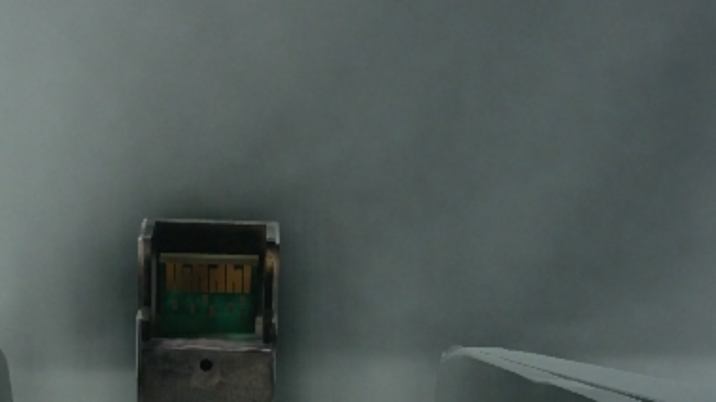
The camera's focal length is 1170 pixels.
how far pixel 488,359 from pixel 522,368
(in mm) About 9 mm.
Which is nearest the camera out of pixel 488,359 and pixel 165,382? Pixel 488,359.
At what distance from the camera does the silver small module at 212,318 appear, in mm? About 112 mm.
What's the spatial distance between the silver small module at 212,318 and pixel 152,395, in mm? About 9 mm.
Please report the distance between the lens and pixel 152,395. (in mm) About 111 mm.
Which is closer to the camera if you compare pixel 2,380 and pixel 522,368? Pixel 522,368.
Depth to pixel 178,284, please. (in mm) About 110 mm.
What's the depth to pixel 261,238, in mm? About 114 mm.
